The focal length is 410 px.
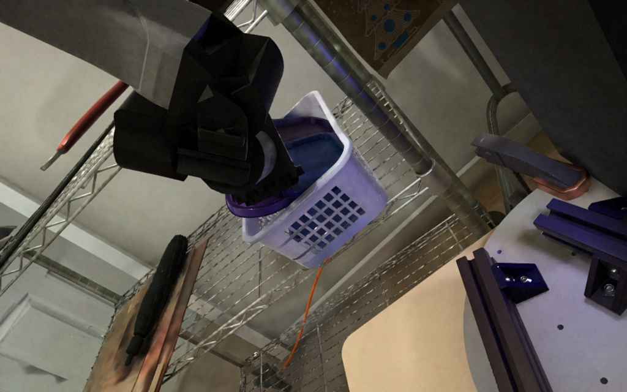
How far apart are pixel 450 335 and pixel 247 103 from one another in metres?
0.25

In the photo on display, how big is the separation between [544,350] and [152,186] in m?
1.13

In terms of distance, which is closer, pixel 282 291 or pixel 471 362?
pixel 471 362

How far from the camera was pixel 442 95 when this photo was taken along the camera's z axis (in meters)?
1.27

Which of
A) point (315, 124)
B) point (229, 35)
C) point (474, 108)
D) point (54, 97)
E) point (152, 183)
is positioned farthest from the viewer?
point (474, 108)

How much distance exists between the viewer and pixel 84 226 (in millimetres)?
1216

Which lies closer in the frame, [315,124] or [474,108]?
[315,124]

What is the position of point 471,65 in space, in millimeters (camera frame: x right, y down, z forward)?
(482, -396, 1250)

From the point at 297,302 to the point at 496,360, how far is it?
4.261 feet

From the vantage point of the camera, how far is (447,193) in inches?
22.38

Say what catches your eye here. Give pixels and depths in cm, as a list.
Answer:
- grey metal stand [495,87]: 112.7 cm
- plastic basket [352,165]: 51.2 cm
- flat brown slab [157,349]: 76.9 cm
- black furled folding umbrella [179,251]: 93.3 cm

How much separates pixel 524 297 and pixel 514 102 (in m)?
1.21

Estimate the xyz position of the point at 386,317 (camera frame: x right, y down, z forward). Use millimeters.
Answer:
(72, 120, 406)

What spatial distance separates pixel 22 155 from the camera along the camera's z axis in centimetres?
109.3

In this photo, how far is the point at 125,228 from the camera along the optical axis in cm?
124.6

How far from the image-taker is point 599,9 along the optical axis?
15.6 centimetres

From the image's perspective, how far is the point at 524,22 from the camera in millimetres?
216

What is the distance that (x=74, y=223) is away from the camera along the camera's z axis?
119.2cm
